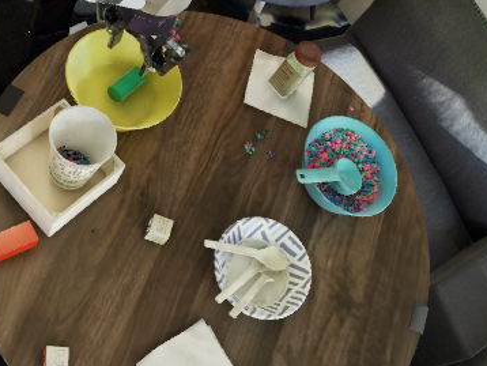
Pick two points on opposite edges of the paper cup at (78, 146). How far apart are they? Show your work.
Actual span ≈ 8.6 cm
Edges: (50, 146), (115, 146)
Apparent span = 115 - 50 = 65 px
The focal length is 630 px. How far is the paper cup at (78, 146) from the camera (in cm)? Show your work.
Depth = focal length · actual span / apparent span = 630 · 8.6 / 65 = 83.4 cm
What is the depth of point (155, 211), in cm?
91.2
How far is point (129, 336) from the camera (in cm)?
82.6
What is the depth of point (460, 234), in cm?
195.1
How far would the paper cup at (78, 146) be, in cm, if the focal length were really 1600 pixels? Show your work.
Depth = focal length · actual span / apparent span = 1600 · 8.6 / 65 = 211.7 cm
